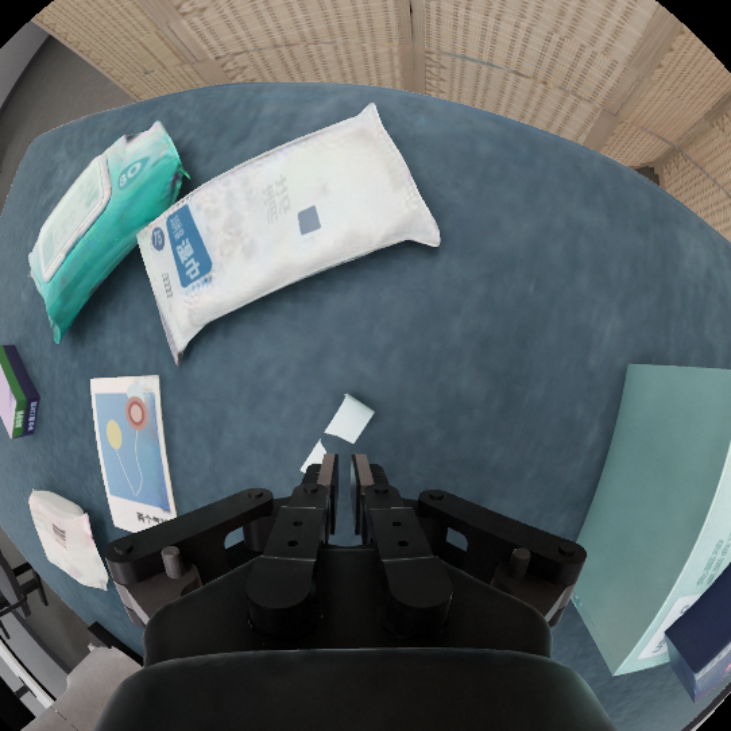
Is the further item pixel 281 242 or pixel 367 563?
pixel 281 242

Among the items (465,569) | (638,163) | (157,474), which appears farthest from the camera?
(638,163)

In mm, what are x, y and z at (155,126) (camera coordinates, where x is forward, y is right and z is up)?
(187, -168, 199)

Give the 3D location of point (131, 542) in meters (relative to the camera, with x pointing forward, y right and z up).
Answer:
(0.061, -0.059, -0.044)

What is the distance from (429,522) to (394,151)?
0.647 ft

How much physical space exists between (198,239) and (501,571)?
0.719 feet

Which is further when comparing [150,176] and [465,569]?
[150,176]

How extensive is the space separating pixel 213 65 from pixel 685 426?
3.197ft

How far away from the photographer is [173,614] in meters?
0.045

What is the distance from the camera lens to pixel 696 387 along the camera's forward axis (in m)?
0.107

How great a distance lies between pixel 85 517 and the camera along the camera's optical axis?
22.2 centimetres

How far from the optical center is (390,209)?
0.176 meters

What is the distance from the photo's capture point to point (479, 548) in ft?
0.273

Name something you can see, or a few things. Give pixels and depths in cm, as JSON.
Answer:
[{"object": "thin curved strip", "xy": [352, 410], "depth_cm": 19.9}, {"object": "green box", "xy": [699, 488], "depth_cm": 9.0}, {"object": "white tissue pack", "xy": [76, 556], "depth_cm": 21.4}, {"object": "green wet wipes pack", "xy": [109, 220], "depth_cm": 16.9}]

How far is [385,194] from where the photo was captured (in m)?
0.176

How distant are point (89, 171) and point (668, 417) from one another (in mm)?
419

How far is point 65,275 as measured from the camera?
17.7 centimetres

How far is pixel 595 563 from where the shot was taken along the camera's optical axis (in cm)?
14.9
